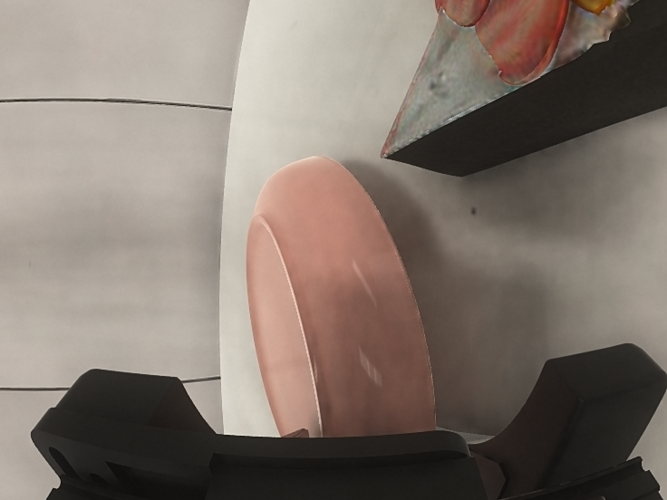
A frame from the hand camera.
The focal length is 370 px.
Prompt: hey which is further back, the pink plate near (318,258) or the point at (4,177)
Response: The point at (4,177)

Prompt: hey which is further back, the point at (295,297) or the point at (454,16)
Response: The point at (295,297)

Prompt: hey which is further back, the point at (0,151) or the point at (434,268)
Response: The point at (0,151)

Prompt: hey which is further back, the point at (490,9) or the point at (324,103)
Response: The point at (324,103)

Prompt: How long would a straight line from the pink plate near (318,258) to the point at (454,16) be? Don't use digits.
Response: Three inches

